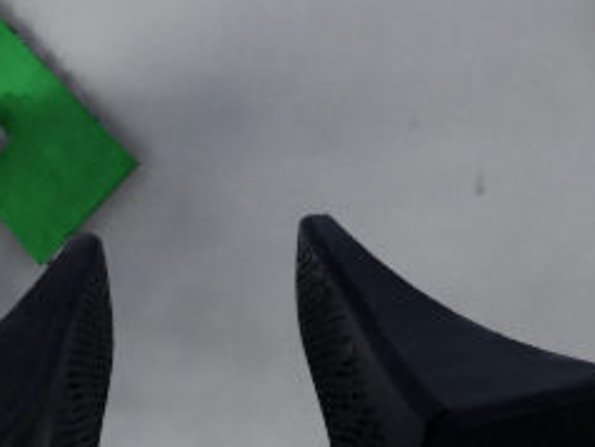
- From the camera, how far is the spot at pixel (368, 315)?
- ~0.089 m
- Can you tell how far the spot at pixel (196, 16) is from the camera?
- ~0.281 m
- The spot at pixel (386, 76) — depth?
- ~0.272 m
